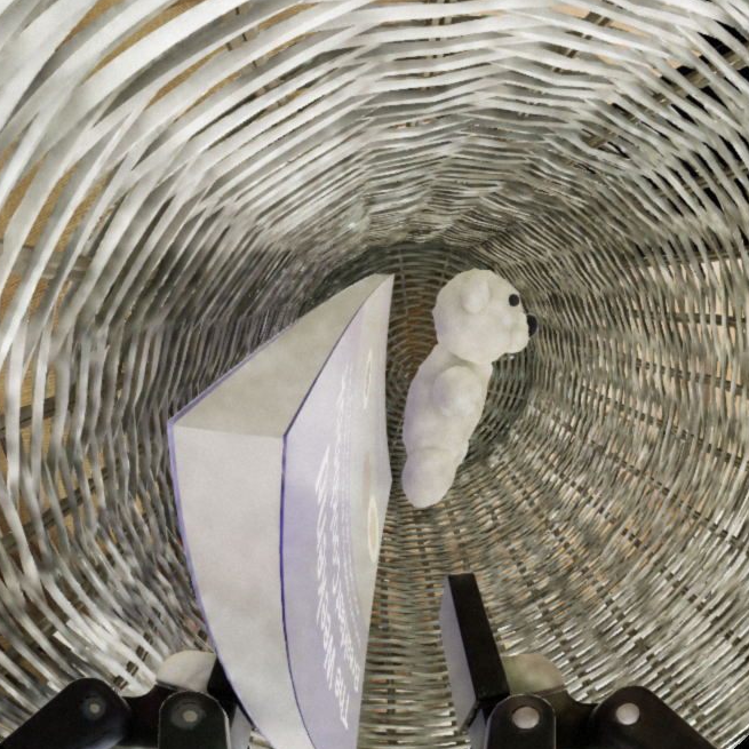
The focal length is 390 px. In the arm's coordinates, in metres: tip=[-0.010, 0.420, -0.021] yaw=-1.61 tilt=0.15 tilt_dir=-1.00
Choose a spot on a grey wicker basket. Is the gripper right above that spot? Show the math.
Grey wicker basket: pixel (273, 174)
Spot straight below the gripper: (349, 520)
Error right in the picture: about -0.018 m
Error up in the picture: about 0.104 m
Picture right, in the arm's axes = (cos(yaw), sin(yaw)) = (cos(-1.61), sin(-1.61)) = (-0.039, -0.999)
Picture up, in the arm's axes = (-sin(yaw), cos(yaw)) = (0.999, -0.039)
Move = error right * picture right + error up * picture up = -0.018 * (-0.039, -0.999) + 0.104 * (0.999, -0.039) = (0.105, 0.014) m
Target = tip + move = (-0.010, 0.420) + (0.105, 0.014) = (0.095, 0.434) m
Length of the move = sqrt(0.105^2 + 0.014^2) = 0.106 m
Lined up (within 0.02 m)? 0.106 >= 0.02, so no
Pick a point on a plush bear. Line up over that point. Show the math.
Plush bear: pixel (478, 335)
Spot straight below the gripper: (349, 520)
Error right in the picture: about 0.067 m
Error up in the picture: about 0.056 m
Picture right, in the arm's axes = (cos(yaw), sin(yaw)) = (cos(-1.61), sin(-1.61)) = (-0.039, -0.999)
Picture up, in the arm's axes = (-sin(yaw), cos(yaw)) = (0.999, -0.039)
Move = error right * picture right + error up * picture up = 0.067 * (-0.039, -0.999) + 0.056 * (0.999, -0.039) = (0.053, -0.069) m
Target = tip + move = (-0.010, 0.420) + (0.053, -0.069) = (0.043, 0.351) m
Length of the move = sqrt(0.053^2 + (-0.069)^2) = 0.087 m
Lined up before moving (within 0.02 m)? 0.087 >= 0.02, so no
